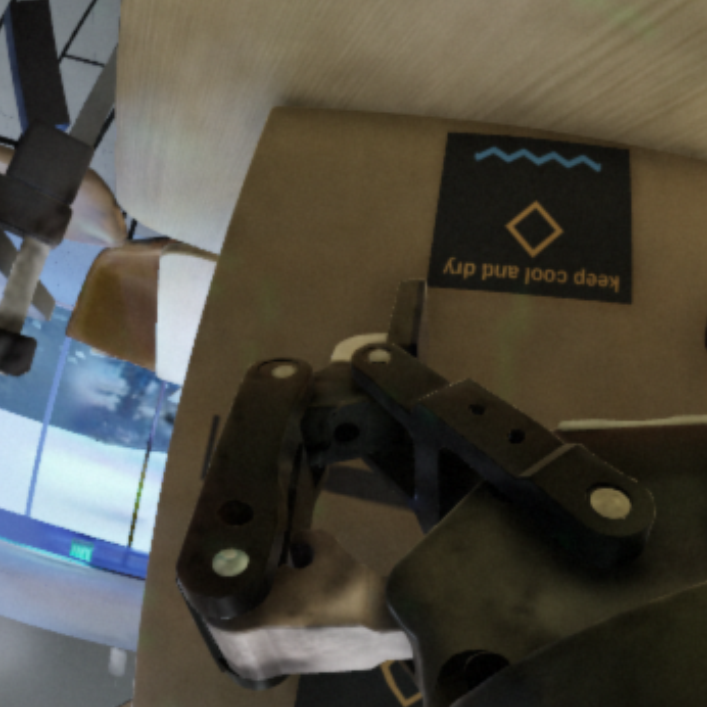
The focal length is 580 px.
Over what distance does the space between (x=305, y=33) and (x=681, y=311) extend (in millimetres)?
159

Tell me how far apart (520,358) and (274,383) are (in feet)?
0.318

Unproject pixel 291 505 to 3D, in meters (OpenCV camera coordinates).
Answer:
(-0.010, 0.024, 0.091)

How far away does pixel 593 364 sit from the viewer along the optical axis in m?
0.173

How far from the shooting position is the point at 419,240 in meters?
0.195

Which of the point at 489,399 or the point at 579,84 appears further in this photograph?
the point at 579,84

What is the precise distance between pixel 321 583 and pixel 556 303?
0.134m

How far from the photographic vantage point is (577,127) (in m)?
0.190

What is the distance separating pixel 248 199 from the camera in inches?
8.40

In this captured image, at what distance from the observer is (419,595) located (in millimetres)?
69

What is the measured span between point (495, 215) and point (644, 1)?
88mm

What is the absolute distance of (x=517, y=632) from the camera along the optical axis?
2.43 inches

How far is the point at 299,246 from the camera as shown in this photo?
20.4cm

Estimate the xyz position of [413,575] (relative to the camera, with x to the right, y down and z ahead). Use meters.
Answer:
(0.007, 0.029, 0.072)

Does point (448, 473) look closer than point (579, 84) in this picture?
Yes

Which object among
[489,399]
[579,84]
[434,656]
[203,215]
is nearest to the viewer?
[434,656]

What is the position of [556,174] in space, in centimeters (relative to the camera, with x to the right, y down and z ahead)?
(7.1, -6.3, 19.0)

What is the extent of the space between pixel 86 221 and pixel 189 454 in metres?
1.236

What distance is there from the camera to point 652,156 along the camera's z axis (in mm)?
185

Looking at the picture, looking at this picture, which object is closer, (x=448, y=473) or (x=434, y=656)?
(x=434, y=656)

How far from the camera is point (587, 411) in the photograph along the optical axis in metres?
0.170

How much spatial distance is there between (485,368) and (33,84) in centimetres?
27.3

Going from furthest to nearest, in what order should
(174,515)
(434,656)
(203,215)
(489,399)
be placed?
(203,215)
(174,515)
(489,399)
(434,656)
